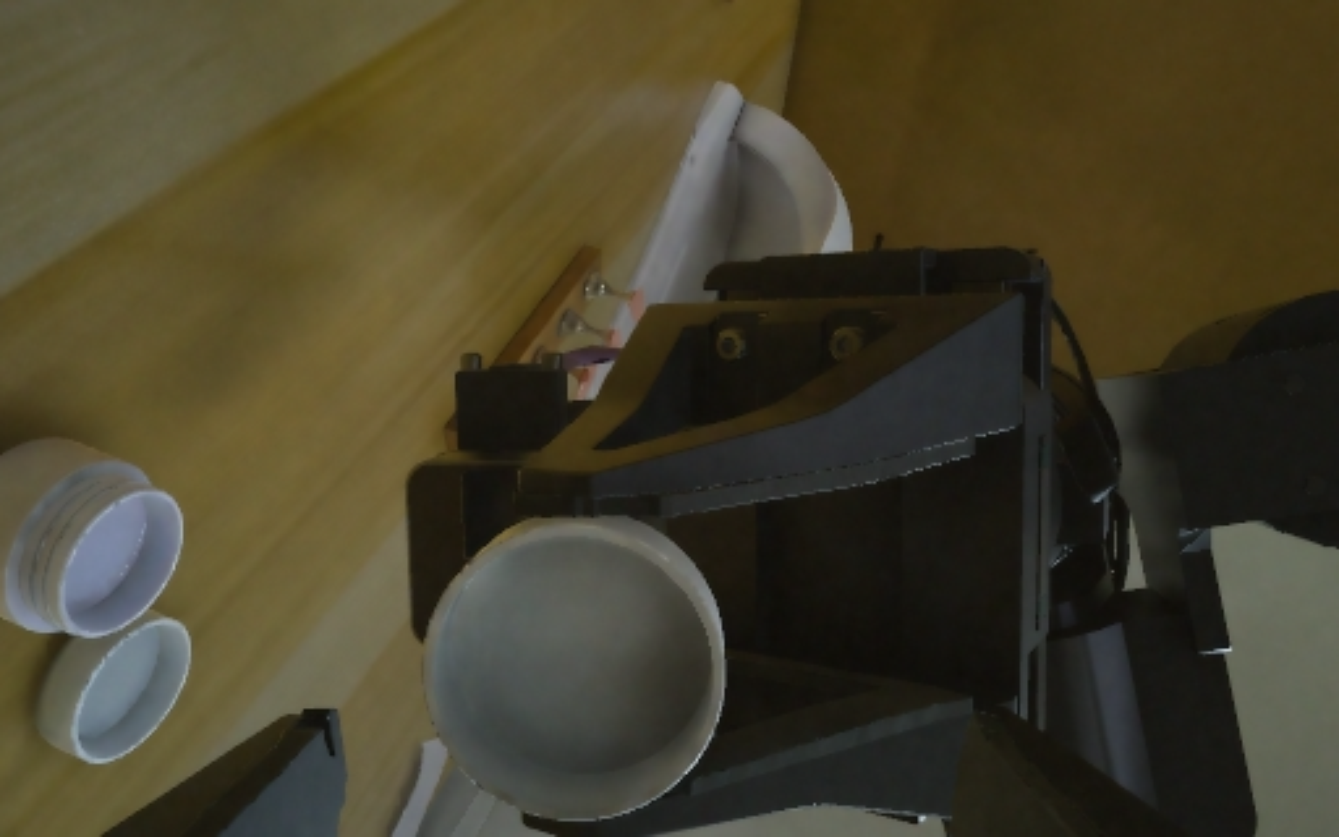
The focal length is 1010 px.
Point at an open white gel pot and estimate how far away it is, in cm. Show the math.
Pixel: (82, 506)
Opposite edges: (91, 447), (91, 638)
Size in pixels = 638 − 447 = 191 px
True size ≈ 3.5 cm
Depth = focal length × true size ÷ size in pixels = 1010 × 3.5 ÷ 191 = 18.5 cm
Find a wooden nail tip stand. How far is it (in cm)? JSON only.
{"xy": [579, 270], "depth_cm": 41.3}
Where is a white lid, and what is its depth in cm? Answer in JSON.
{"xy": [124, 694], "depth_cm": 23.2}
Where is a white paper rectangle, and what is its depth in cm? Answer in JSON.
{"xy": [409, 817], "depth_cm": 43.5}
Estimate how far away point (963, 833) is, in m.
0.095
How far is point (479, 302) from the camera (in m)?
0.350
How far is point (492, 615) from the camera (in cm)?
12.0
